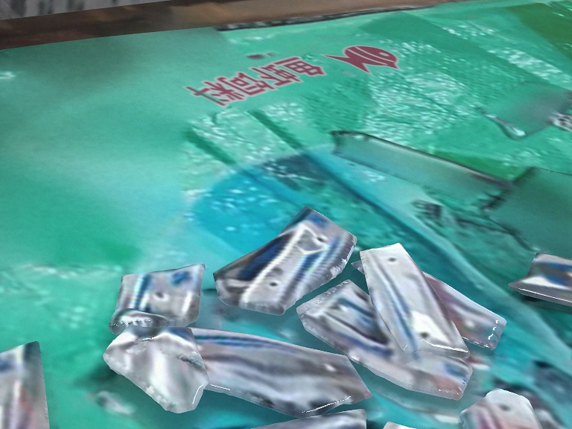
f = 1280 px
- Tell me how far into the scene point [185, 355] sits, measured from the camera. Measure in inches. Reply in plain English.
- The distance between the lens and point [185, 355] is 11.8 inches.
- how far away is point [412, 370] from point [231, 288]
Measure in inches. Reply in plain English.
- The distance of point [231, 288] from point [412, 370] is about 2.1 inches.
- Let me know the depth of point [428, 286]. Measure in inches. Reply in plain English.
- Relative to the camera, point [428, 286] sits at a depth of 13.6 inches.
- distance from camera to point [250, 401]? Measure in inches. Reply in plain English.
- The distance from the camera to point [250, 401] is 11.8 inches.
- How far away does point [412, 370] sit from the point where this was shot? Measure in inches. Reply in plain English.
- Along the camera's viewing axis, point [412, 370] is 12.6 inches out.
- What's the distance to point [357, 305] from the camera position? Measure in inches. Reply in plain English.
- Looking through the camera, point [357, 305] is about 13.6 inches away.
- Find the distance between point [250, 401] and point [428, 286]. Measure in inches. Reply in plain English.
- Point [428, 286] lies at a distance from point [250, 401] of about 2.7 inches.
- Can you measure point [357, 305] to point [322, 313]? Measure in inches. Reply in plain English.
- The straight-line distance between point [357, 305] and point [322, 313] is 0.5 inches.
